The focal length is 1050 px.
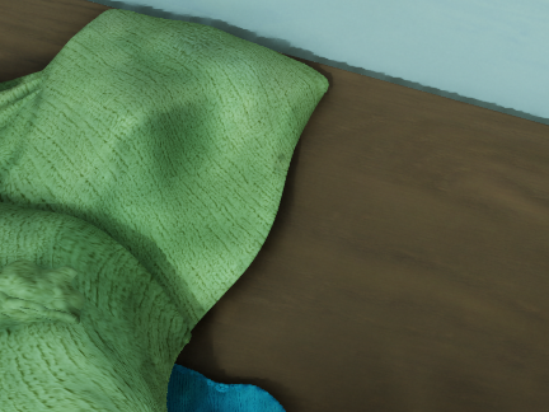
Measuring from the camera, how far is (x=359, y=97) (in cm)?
65.3

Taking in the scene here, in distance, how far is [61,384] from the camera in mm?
526

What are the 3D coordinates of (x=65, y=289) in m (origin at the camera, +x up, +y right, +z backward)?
(-0.041, -0.102, -0.522)

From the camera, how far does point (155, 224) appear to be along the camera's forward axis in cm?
57.6

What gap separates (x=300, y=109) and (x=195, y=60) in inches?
2.86

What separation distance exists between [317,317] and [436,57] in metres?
0.172

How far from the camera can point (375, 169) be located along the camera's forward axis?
0.643 metres

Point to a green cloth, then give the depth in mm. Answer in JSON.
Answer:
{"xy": [13, 266], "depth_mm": 520}

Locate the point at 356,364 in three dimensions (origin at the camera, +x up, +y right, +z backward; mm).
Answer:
(-93, 48, -614)

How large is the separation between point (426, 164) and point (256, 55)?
4.96 inches

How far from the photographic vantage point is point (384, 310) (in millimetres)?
623

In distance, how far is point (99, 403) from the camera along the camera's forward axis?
53.0 cm

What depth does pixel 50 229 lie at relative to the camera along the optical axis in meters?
0.533

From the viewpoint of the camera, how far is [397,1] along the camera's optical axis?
0.574 meters

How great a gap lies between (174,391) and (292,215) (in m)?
0.125
